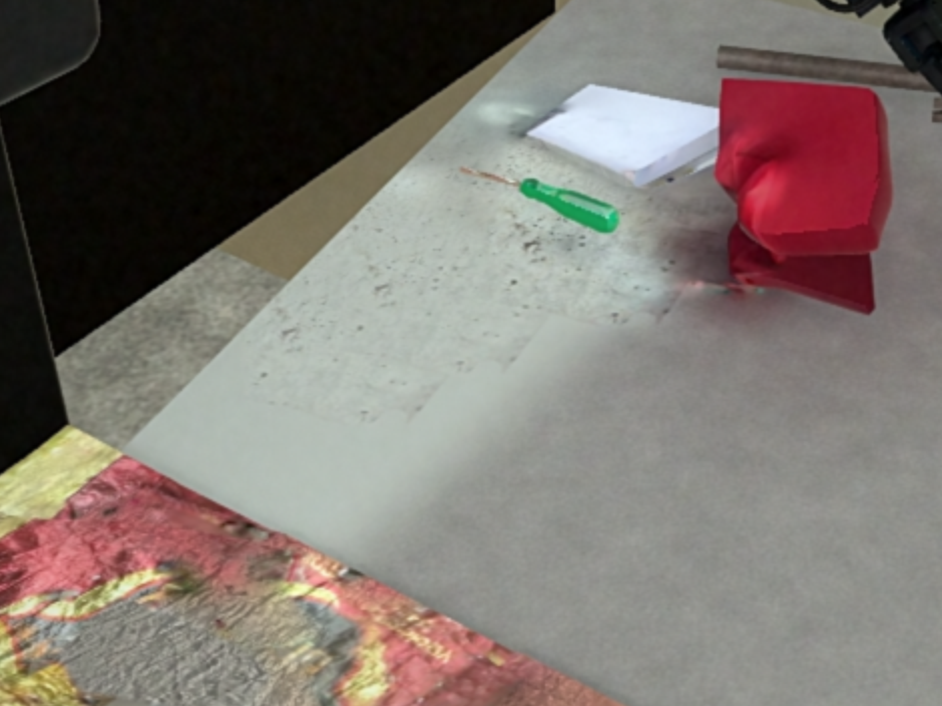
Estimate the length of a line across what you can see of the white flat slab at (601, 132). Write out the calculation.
Actual size ≈ 15.7 cm
Edges: (537, 121), (703, 152)
Size in the image = √((703 - 537)² + (152 - 121)²) = 169 px
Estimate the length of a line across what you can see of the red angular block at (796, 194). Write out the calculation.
Actual size ≈ 14.6 cm
Edges: (721, 189), (891, 202)
Size in the image = √((891 - 721)² + (202 - 189)²) = 170 px
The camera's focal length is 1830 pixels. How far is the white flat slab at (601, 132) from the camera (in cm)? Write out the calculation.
Depth = focal length × actual size / size in the image = 1830 × 15.7 / 169 = 170.0 cm
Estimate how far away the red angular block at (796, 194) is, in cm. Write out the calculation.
Depth = focal length × actual size / size in the image = 1830 × 14.6 / 170 = 157.2 cm
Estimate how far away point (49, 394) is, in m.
1.692
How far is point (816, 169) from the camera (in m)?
1.503
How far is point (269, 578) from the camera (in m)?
1.203
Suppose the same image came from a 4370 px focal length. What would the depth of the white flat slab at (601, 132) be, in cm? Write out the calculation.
Depth = focal length × actual size / size in the image = 4370 × 15.7 / 169 = 406.0 cm
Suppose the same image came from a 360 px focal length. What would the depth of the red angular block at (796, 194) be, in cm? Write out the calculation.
Depth = focal length × actual size / size in the image = 360 × 14.6 / 170 = 30.9 cm
